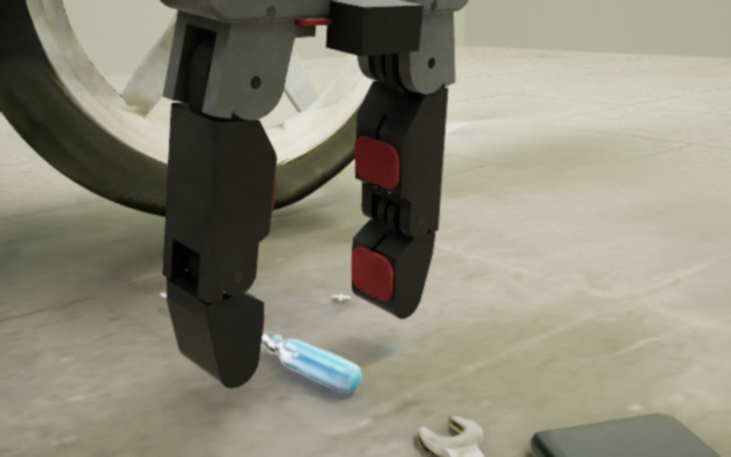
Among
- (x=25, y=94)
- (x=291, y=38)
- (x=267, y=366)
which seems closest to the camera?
(x=291, y=38)

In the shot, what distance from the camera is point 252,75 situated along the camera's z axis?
14.54 inches

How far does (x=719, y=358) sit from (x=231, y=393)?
0.295m

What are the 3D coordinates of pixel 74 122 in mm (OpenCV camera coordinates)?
(-244, -89, 693)

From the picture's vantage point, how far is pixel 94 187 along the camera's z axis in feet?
2.390

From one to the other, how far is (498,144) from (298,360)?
2.594 ft

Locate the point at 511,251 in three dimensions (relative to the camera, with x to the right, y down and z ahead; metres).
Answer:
(0.127, 0.020, 0.717)

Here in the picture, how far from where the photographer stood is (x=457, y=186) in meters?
0.958

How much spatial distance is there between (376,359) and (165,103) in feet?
4.479

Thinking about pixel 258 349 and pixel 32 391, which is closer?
pixel 258 349

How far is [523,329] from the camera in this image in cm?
55.4

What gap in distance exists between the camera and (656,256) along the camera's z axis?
696 mm

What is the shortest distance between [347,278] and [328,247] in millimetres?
86

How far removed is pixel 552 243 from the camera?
737 mm

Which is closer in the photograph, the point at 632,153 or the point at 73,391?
the point at 73,391

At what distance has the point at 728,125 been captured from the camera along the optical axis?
4.366 feet

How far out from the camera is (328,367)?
468mm
